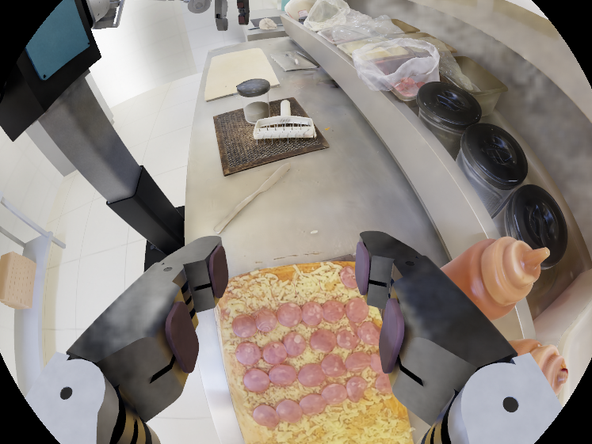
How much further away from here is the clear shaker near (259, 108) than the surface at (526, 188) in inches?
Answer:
12.1 in
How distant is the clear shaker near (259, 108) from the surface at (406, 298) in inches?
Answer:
20.6 in
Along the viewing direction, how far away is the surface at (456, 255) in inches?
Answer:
11.7 in
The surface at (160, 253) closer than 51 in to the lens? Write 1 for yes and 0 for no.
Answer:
1
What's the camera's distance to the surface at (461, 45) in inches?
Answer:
14.8 in
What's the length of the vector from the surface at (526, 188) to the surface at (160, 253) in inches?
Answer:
52.8 in
